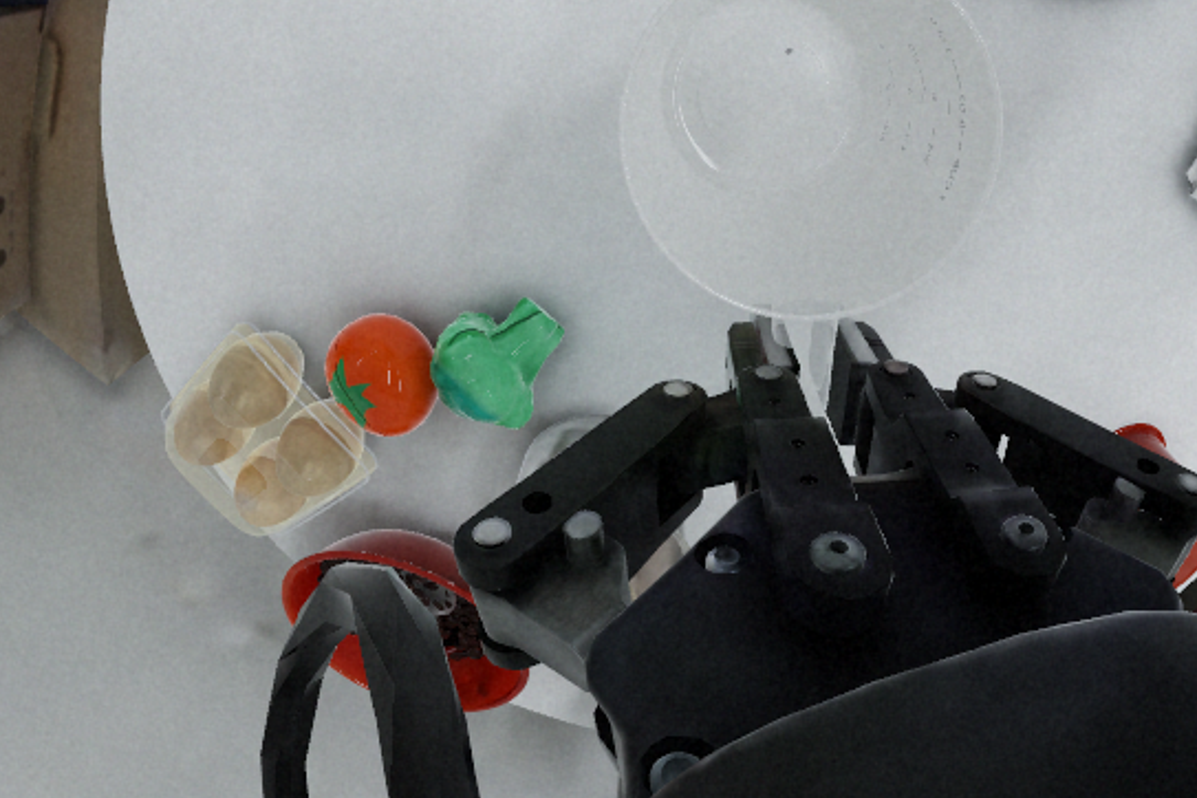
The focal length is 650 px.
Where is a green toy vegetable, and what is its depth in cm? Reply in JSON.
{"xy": [472, 353], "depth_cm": 26.4}
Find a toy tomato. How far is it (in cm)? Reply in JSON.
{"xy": [400, 358], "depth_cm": 26.9}
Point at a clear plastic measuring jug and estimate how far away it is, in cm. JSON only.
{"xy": [836, 197], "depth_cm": 19.2}
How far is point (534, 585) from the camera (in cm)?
8.3
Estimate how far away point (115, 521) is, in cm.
48.0
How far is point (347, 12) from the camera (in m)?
0.243
